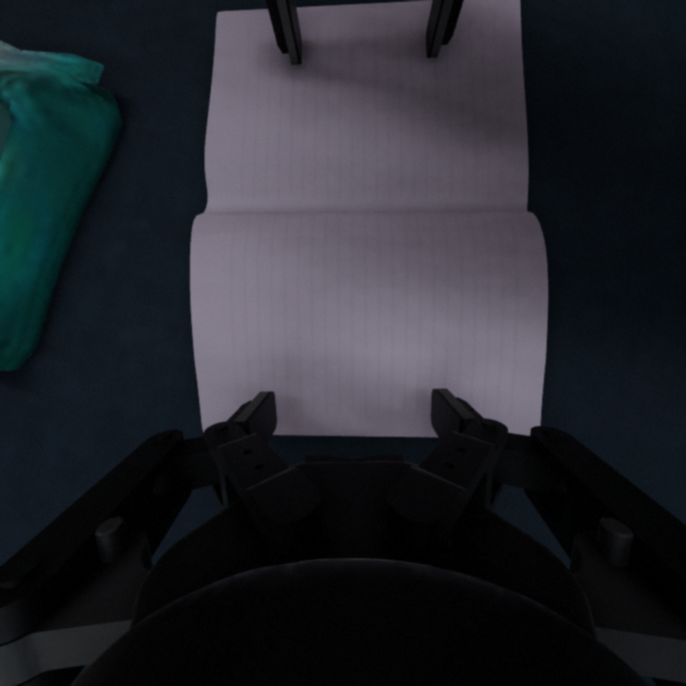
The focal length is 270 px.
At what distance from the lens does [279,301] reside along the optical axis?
0.520ft

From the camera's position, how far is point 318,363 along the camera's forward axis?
0.161m

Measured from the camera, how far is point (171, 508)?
89mm

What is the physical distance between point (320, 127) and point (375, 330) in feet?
0.463

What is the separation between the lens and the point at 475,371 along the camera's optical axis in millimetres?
159

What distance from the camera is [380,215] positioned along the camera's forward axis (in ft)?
0.546

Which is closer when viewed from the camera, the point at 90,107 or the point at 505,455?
the point at 505,455

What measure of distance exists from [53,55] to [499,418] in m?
0.360

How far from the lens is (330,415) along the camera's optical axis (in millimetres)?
166

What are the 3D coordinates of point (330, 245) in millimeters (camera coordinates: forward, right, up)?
(159, -7, 58)

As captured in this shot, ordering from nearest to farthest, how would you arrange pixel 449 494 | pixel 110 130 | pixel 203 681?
pixel 203 681 → pixel 449 494 → pixel 110 130

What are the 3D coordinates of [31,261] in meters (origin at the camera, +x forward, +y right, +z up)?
(0.167, -0.195, 0.051)

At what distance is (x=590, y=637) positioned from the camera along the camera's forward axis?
25mm

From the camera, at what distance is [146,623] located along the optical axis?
26 mm

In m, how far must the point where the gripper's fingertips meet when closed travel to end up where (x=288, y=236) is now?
0.106

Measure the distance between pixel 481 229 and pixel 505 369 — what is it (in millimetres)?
85

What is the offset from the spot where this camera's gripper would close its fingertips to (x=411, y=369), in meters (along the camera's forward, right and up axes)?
(0.008, 0.035, 0.018)

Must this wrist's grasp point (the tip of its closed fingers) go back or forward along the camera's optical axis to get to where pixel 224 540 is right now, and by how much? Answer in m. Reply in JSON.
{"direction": "back", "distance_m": 0.096}

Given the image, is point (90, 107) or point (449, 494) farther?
point (90, 107)

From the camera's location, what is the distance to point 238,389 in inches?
6.53

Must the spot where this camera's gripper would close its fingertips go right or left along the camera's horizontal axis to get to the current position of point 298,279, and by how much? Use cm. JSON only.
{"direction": "left", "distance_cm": 3.2}

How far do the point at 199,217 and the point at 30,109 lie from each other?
0.329 feet

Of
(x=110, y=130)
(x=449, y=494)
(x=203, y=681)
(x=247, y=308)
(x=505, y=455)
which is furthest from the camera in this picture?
(x=110, y=130)

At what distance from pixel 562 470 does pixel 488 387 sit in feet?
0.286

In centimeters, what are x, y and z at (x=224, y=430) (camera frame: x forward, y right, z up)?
(10.0, -4.5, -3.3)

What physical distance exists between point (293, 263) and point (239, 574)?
15.0cm
